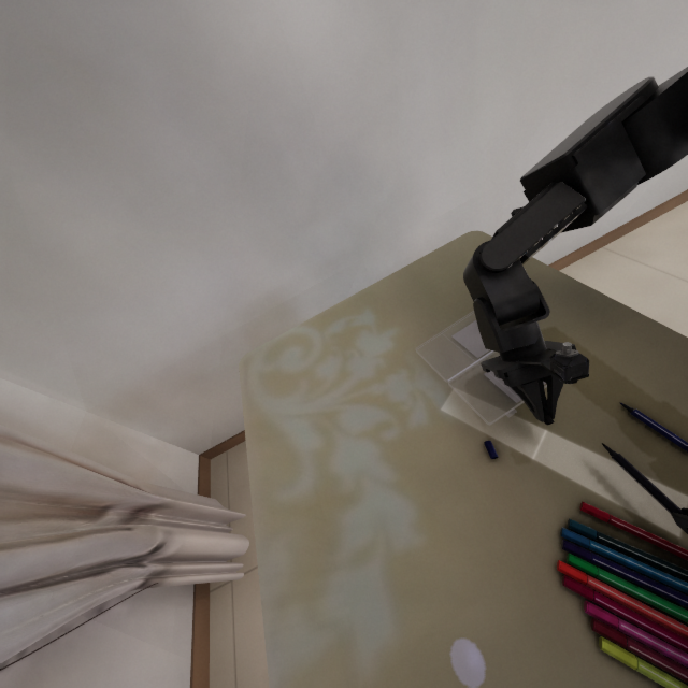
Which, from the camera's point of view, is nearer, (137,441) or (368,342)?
(368,342)

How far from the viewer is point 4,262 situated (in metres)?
0.668

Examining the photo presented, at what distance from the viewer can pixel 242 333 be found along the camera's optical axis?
104.8 cm

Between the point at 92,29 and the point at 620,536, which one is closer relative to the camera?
the point at 620,536

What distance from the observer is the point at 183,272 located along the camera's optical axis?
0.826 meters

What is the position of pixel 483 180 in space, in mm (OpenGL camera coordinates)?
(509, 599, -969)

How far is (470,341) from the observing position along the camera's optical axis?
0.556m

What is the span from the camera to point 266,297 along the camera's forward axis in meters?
0.979

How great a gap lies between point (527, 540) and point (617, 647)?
0.103 metres

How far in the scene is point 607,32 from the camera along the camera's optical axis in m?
0.793

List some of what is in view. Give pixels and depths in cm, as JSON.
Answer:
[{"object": "black marker", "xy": [659, 497], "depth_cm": 30.4}, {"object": "yellow-green marker cap", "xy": [616, 651], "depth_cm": 27.4}, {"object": "dark magenta marker", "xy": [603, 601], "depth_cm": 29.6}, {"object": "blue marker", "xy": [632, 412], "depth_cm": 38.9}, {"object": "dark green marker", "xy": [642, 554], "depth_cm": 30.7}]

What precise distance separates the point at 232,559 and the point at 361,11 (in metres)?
1.863

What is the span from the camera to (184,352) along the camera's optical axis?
1.013 meters

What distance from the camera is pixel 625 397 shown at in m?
0.410

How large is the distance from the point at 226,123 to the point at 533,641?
106.0cm

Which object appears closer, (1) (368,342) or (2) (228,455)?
(1) (368,342)

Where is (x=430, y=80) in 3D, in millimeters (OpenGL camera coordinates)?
(235, 717, -721)

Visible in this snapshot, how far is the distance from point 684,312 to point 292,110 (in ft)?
5.630
